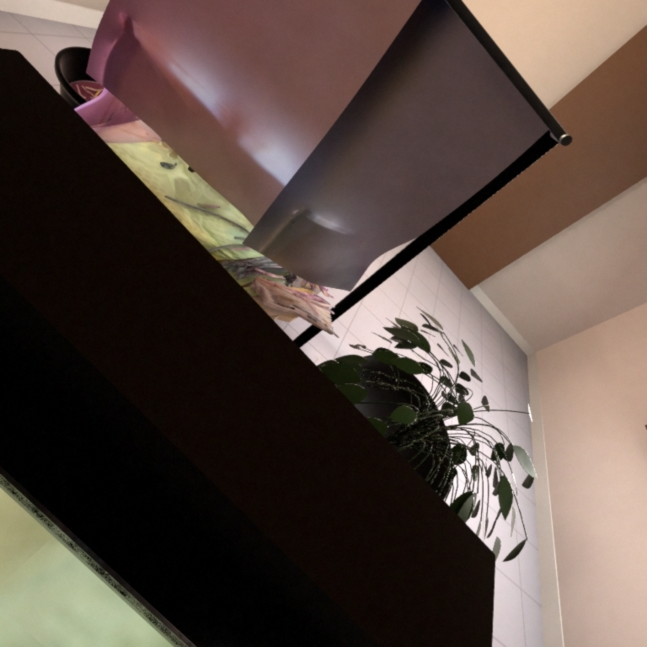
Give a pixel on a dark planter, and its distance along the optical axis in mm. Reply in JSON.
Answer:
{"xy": [370, 389], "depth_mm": 1041}

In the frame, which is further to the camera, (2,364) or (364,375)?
(364,375)

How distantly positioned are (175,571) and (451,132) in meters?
1.01

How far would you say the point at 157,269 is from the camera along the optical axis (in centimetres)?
47.4

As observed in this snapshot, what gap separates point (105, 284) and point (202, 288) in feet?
0.40

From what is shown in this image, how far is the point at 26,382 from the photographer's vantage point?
1.568 ft

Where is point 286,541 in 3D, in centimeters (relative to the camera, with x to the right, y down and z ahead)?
(-4.2, 24.8, 39.8)

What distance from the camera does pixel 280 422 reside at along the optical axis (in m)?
0.47

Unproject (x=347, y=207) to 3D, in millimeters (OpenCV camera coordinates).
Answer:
(61, -294, 887)

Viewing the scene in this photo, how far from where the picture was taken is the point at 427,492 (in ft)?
1.90

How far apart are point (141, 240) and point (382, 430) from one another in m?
0.51

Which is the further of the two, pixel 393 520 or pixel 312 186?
pixel 312 186

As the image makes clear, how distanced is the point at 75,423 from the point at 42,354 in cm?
11.9

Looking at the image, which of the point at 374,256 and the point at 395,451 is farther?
the point at 374,256

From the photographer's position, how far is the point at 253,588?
0.49 metres

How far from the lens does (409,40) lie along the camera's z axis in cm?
67.3

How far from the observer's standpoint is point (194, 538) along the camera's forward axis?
1.627 ft

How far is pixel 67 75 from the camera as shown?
1.29 m
